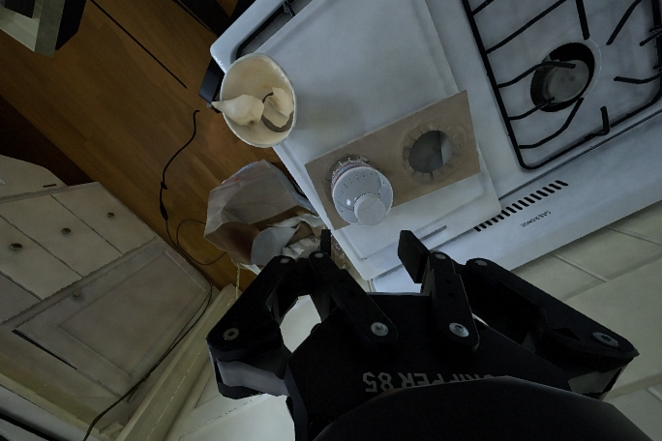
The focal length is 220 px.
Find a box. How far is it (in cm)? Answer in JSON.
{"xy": [415, 160], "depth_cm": 36.5}
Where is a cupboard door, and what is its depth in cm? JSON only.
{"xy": [141, 331], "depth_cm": 109.8}
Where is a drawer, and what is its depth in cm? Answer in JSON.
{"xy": [118, 236], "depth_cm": 126.9}
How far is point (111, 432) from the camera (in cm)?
81.2
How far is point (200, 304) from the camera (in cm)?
144.8
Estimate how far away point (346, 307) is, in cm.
8.0
